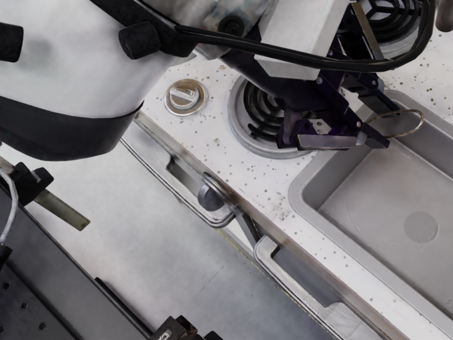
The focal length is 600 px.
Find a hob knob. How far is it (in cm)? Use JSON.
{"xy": [184, 101], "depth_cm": 71.3}
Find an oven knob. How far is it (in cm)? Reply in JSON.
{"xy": [213, 203], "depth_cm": 72.9}
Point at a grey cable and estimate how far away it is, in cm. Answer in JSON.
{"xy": [4, 176], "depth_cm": 52.1}
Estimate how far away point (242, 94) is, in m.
0.711
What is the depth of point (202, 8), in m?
0.307
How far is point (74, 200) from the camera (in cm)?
134.1
